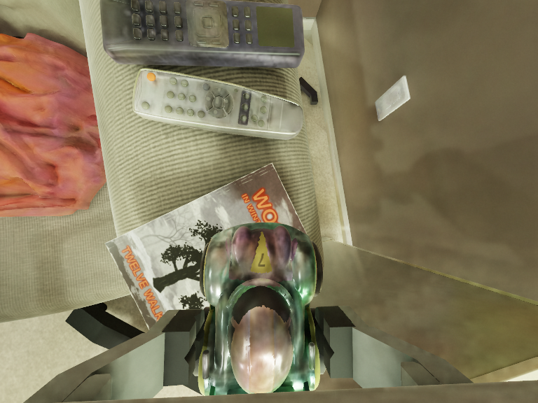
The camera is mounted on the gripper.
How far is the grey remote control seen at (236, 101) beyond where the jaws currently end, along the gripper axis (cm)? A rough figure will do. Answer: I'd say 9 centimeters.
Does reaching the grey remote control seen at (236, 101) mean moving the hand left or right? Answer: Should be left.
